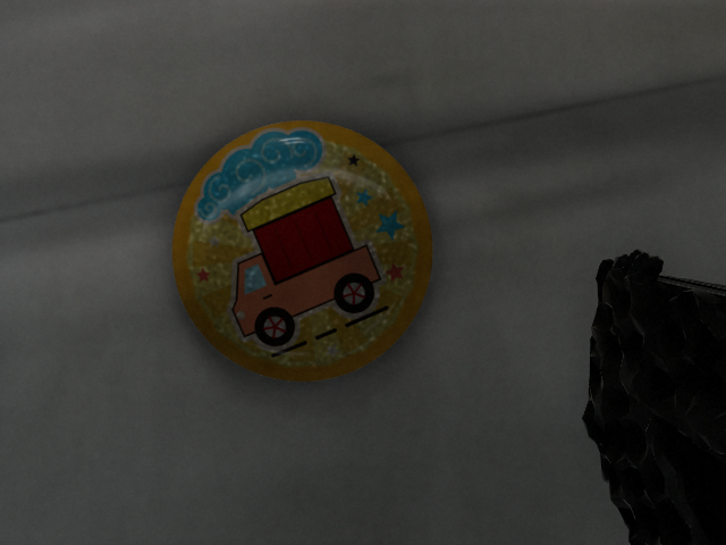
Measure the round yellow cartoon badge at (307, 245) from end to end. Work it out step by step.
Actual size ≈ 4.2 cm
Endpoints: (210, 343), (394, 159)
Size in the image = √((394 - 210)² + (343 - 159)²) = 260 px
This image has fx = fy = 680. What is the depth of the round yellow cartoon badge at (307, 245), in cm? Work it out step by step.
Distance from the camera = focal length · actual size / size in the image = 680 · 4.2 / 260 = 11.0 cm
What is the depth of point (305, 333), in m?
0.11
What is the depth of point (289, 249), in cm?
10.8
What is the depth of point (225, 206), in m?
0.11
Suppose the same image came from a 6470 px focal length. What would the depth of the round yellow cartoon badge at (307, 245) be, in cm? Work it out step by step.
Distance from the camera = focal length · actual size / size in the image = 6470 · 4.2 / 260 = 104.5 cm
